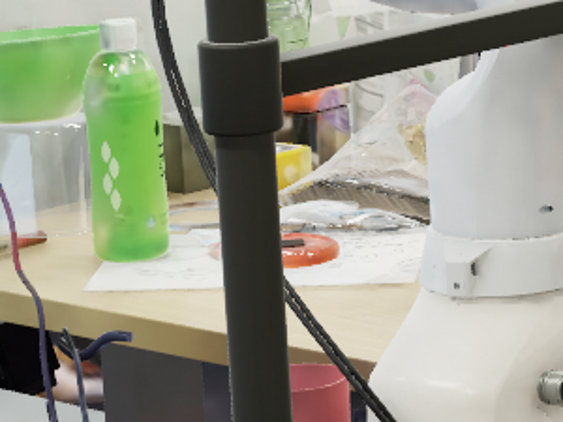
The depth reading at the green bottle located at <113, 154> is 3.66 m.
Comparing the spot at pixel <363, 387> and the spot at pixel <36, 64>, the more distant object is the spot at pixel <36, 64>.
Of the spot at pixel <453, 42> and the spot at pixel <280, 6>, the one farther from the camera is the spot at pixel <280, 6>.
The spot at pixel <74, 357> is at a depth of 3.02 m.
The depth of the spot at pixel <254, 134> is 2.25 m.
